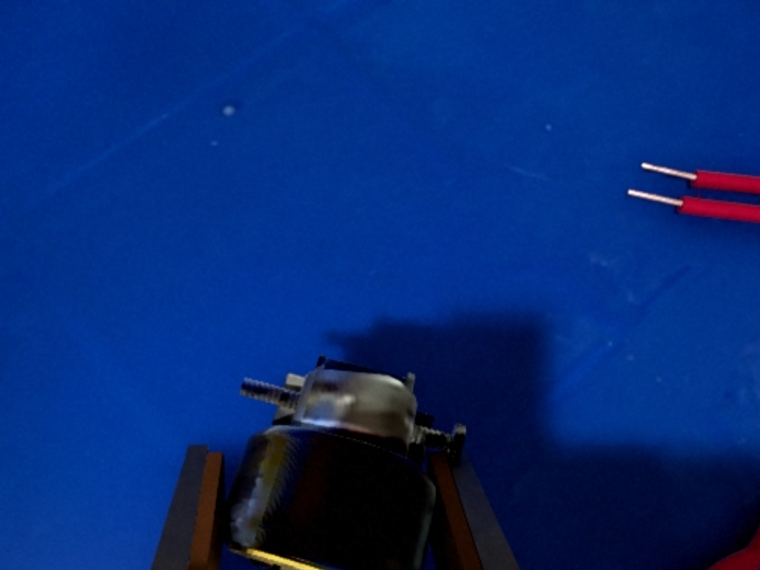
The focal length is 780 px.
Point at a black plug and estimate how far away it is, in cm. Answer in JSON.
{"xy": [343, 456], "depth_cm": 12.9}
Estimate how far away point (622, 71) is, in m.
0.253
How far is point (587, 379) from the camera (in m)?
0.216
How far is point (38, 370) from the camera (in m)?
0.217
